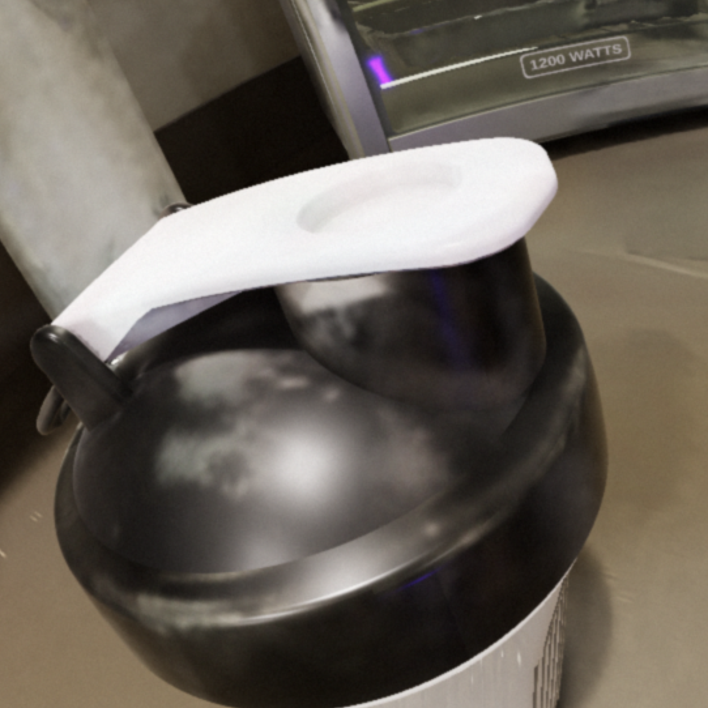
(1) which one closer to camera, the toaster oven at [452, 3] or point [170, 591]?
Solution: point [170, 591]
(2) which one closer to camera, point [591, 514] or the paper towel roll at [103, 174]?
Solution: point [591, 514]
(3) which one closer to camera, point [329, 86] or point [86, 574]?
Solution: point [86, 574]
